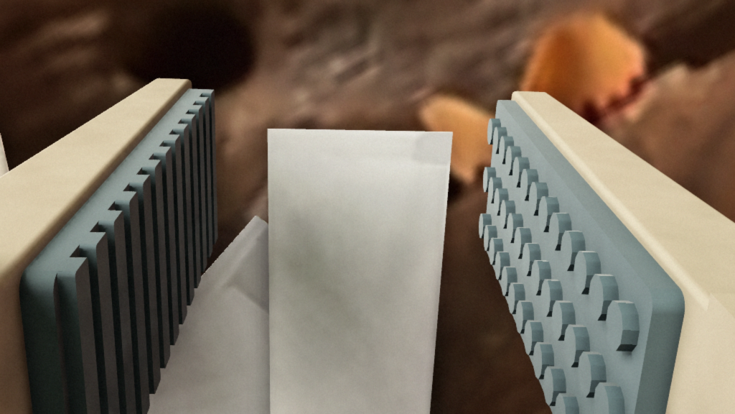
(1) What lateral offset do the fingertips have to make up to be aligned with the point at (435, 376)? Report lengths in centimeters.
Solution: 1.3 centimeters right.
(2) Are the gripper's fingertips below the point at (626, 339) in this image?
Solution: No.
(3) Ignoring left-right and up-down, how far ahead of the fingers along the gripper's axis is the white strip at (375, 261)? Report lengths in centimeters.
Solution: It's 0.7 centimeters.
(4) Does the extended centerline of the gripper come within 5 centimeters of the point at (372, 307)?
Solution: Yes.
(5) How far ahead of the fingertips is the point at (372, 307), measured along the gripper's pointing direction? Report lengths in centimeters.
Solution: Approximately 0.7 centimeters.
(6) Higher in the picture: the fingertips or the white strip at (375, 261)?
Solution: In the picture, the fingertips appear higher than the white strip at (375, 261).
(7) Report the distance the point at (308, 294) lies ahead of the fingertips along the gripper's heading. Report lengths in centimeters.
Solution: That'd be 0.7 centimeters.
